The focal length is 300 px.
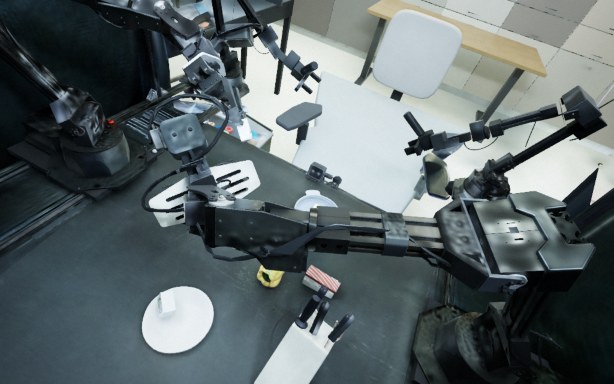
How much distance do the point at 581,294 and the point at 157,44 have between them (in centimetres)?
130.3

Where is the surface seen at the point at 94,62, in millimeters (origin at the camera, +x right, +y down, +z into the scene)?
(-565, -343, 801)

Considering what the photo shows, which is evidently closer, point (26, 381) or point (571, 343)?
point (26, 381)

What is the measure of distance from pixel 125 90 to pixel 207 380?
86.5 cm

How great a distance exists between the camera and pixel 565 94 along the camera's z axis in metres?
0.73

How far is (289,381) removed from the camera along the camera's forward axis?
0.48 m

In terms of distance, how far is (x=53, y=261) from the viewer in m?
0.59

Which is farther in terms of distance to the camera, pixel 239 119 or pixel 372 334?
pixel 372 334

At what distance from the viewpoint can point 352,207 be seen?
33.99 inches

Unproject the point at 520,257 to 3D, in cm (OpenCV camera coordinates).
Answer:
(20.4, 6.2, 28.8)

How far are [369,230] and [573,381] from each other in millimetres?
610

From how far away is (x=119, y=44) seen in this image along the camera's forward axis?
32.55 inches

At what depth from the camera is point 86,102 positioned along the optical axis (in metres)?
0.68

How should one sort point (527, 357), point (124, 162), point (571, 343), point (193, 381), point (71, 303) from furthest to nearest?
point (124, 162) > point (571, 343) > point (71, 303) > point (193, 381) > point (527, 357)

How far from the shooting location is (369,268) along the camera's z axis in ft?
2.40

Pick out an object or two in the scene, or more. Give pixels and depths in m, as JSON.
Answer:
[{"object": "sharpening steel", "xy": [310, 311], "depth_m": 0.464}, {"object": "white block", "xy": [166, 309], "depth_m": 0.535}, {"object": "white round plate", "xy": [169, 330], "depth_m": 0.550}, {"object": "cleaver", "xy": [342, 326], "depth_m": 0.441}]

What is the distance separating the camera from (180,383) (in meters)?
0.50

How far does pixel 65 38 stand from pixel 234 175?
0.64 meters
